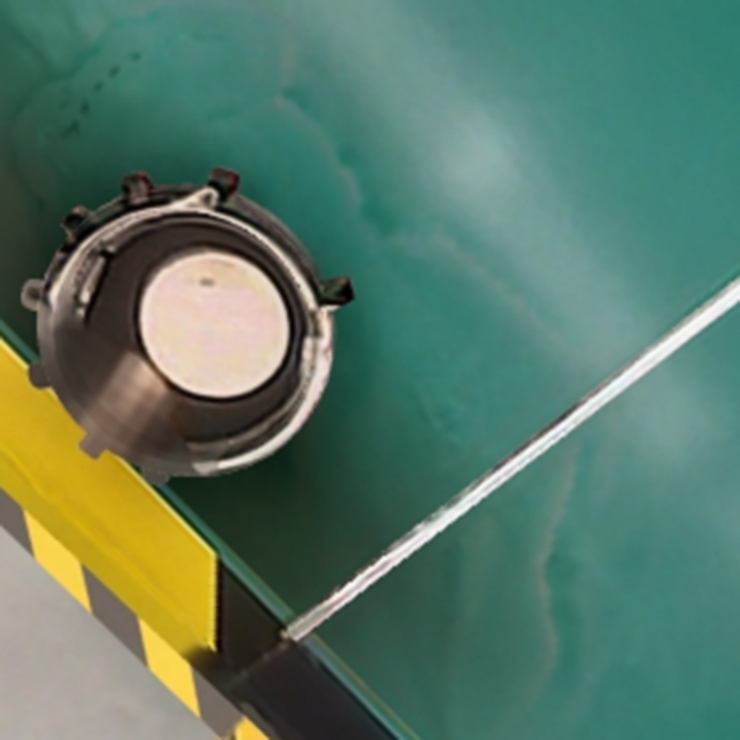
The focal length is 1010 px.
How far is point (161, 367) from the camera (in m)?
0.172
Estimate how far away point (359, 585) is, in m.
0.188
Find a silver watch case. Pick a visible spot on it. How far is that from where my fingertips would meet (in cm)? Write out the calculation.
Where the fingertips would meet: at (379, 449), depth ≈ 6.9 cm
Silver watch case: at (235, 335), depth ≈ 17.0 cm
Forward = object depth - fingertip depth = 17.0 - 6.9 = 10.1 cm
Right of the fingertips ≈ -2.7 cm
Down from the fingertips ≈ -2.2 cm
Distance = √(forward² + right² + down²) = √(10.1² + (-2.7)² + (-2.2)²) = 10.7 cm
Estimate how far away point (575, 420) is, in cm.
17.7
